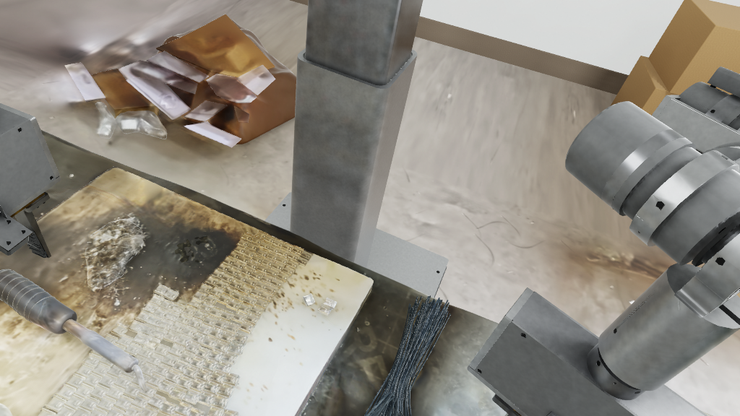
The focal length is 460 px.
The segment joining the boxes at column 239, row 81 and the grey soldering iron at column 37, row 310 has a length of 164.7cm.
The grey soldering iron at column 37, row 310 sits 54.9cm from the camera.
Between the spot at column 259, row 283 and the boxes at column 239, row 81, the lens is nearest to the spot at column 259, row 283.
